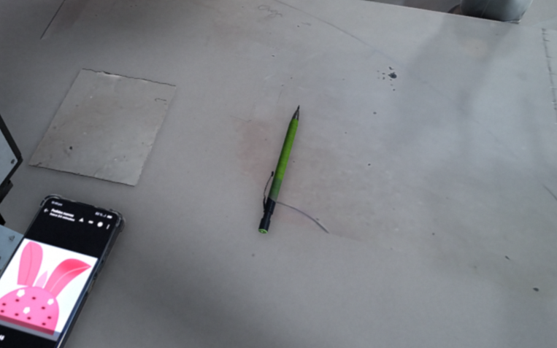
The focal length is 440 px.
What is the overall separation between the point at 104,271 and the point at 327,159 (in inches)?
9.54

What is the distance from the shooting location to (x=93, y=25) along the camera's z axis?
1.809ft

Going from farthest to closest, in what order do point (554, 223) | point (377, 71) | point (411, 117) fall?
1. point (377, 71)
2. point (411, 117)
3. point (554, 223)

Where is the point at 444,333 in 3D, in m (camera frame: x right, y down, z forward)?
(0.142, 0.137, 0.376)

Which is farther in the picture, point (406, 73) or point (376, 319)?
point (406, 73)

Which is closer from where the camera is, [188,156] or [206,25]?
[188,156]

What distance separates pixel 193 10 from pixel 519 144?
0.427 metres

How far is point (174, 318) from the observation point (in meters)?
0.375

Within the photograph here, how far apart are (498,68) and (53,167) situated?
1.710 feet

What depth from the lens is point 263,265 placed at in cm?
40.1

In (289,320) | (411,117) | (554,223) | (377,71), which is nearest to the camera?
(289,320)

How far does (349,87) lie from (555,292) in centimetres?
29.2

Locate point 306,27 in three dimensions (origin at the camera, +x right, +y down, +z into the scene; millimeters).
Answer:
(36, -189, 563)

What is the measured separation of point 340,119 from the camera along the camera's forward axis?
490 mm

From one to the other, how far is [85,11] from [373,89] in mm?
379

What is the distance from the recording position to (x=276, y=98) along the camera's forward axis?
0.502 meters

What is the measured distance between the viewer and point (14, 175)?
43.9cm

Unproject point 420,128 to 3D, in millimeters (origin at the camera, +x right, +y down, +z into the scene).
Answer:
(158, -51, 487)

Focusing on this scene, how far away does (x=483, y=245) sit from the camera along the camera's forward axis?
41.9cm

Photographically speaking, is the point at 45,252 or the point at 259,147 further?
the point at 259,147

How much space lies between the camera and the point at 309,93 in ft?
1.663

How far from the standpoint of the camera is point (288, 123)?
1.588 ft

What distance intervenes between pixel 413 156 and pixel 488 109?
117 millimetres
